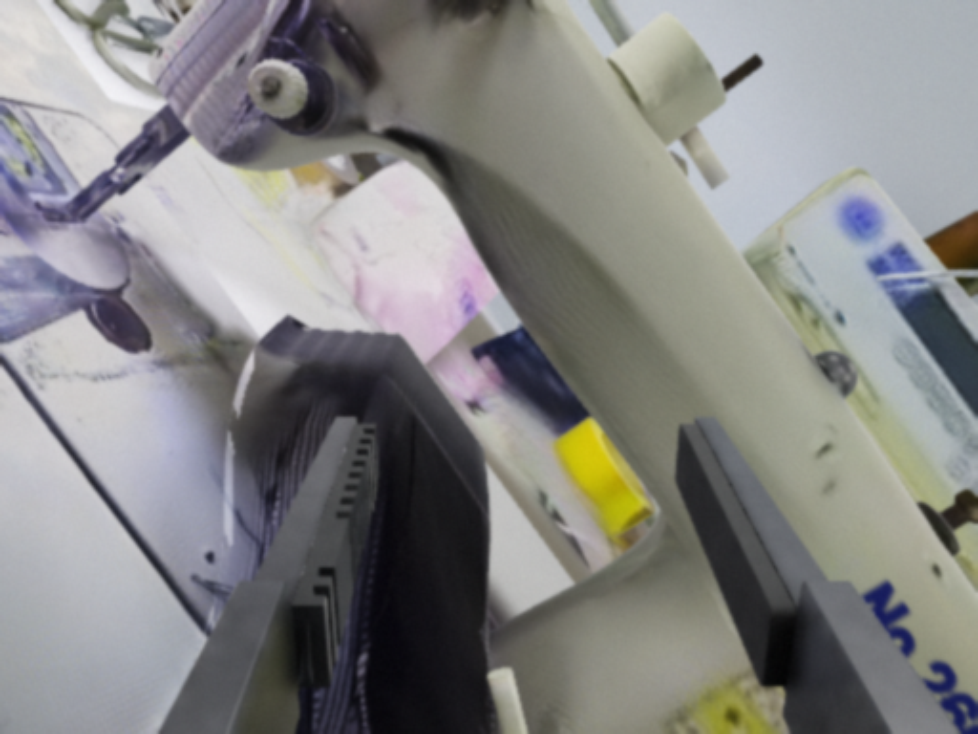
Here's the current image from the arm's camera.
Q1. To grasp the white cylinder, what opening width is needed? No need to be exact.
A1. 0.03 m.

